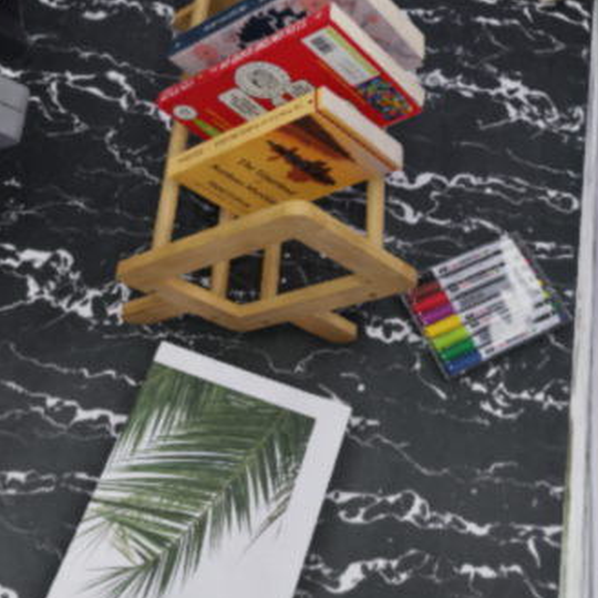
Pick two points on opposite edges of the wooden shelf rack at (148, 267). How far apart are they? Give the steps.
Real span ≈ 22.5 cm
Edge pixels: (156, 222), (410, 290)
Span in pixels = √((410 - 156)² + (290 - 222)²) = 263 px
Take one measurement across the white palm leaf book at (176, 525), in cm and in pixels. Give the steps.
Real span ≈ 17.3 cm
Edge pixels: (91, 496), (300, 569)
Span in pixels = √((300 - 91)² + (569 - 496)²) = 221 px
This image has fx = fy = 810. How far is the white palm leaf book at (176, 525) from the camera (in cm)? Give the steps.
Distance from the camera = focal length · real span / span in pixels = 810 · 17.3 / 221 = 63.4 cm
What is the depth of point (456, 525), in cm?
69.2
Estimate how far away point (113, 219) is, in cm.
79.0
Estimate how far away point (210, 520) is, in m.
0.636
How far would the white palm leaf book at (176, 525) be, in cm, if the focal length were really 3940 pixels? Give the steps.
Distance from the camera = focal length · real span / span in pixels = 3940 · 17.3 / 221 = 308.4 cm
